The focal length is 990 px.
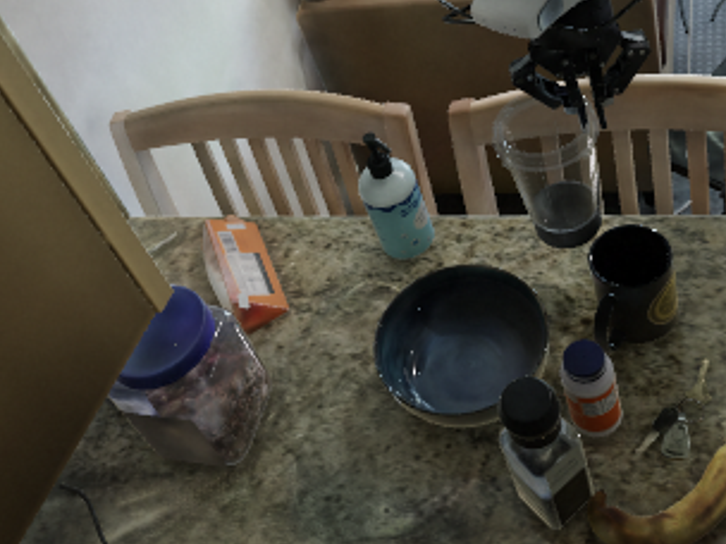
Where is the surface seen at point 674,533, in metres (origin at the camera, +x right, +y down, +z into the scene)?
(0.271, 0.224, 0.887)

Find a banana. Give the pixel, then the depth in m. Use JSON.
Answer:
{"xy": [622, 528], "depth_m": 0.901}

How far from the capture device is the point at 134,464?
1.14 meters

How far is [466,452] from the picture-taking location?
1.03 m

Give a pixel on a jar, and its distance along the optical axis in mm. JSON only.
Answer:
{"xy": [194, 413], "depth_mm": 1011}

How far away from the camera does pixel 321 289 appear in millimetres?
1217

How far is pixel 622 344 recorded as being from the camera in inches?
41.41

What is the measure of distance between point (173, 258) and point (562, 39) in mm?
671

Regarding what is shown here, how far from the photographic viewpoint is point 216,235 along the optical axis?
1.27 meters

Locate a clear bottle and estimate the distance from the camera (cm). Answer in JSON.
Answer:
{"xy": [548, 485], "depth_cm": 88.8}

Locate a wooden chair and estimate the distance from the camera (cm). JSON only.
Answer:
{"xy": [318, 115], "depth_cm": 134.3}

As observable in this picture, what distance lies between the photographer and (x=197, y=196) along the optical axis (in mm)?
1777

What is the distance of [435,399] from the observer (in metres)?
1.06

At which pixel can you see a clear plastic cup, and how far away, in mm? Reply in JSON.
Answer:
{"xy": [557, 144], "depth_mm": 1038}

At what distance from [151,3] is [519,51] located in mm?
805

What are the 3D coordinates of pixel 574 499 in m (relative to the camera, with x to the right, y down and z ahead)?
(0.194, 0.206, 0.934)

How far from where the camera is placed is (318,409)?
1112 mm
